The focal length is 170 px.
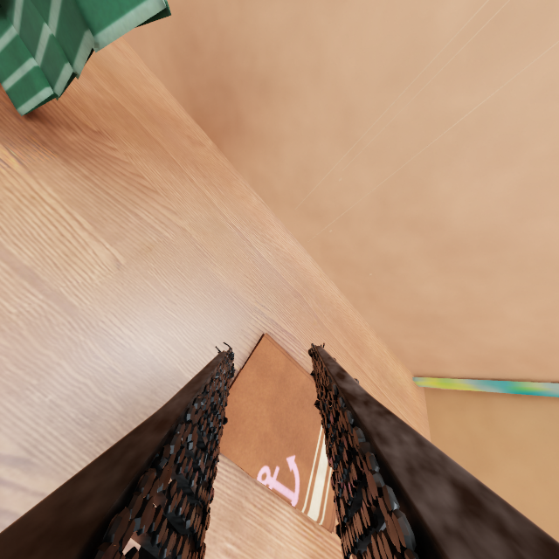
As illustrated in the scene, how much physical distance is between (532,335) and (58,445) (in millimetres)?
794

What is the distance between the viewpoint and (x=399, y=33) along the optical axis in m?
0.242

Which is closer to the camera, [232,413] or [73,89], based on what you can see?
[232,413]

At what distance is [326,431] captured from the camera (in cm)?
6.2

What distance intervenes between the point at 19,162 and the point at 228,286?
12.02 inches

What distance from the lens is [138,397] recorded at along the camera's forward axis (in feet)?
0.629

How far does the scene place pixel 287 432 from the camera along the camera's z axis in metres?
0.254

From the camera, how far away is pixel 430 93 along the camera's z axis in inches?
10.15

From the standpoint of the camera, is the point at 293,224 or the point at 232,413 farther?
the point at 293,224

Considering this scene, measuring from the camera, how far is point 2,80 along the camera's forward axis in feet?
0.709

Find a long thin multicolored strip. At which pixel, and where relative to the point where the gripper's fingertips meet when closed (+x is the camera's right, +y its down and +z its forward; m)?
(547, 386), offset (0.641, 0.220, 0.305)

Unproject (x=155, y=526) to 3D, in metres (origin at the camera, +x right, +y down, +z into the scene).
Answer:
(-0.023, 0.045, 0.030)

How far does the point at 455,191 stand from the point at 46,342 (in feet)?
2.027

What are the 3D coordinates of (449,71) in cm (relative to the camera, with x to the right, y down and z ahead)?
(24.6, -30.1, 24.0)

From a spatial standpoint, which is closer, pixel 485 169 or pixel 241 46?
pixel 485 169

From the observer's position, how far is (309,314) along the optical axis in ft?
1.354

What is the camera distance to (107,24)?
0.444ft

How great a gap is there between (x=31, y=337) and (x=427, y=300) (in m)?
0.688
